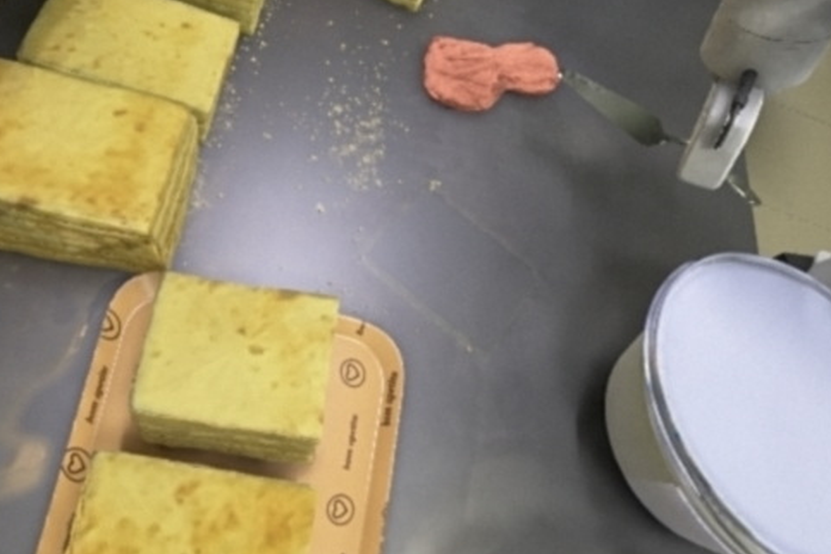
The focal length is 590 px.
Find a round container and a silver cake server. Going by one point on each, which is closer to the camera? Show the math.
Round container: pixel (794, 377), depth ~ 49.1 cm
Silver cake server: pixel (637, 119), depth ~ 62.5 cm
Comparison: 49.1 < 62.5
Answer: round container
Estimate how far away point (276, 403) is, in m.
0.412
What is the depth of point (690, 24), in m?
0.897
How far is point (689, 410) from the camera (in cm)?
45.3
